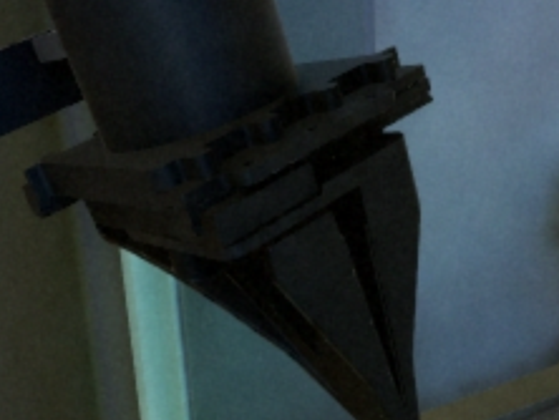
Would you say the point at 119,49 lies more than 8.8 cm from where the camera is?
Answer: Yes.
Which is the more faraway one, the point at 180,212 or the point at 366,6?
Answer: The point at 366,6.
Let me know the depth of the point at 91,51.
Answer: 18.8 cm.
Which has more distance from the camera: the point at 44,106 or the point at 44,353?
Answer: The point at 44,353.
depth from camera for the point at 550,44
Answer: 55.4 cm.
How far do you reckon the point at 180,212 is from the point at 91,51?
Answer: 4.9 cm.
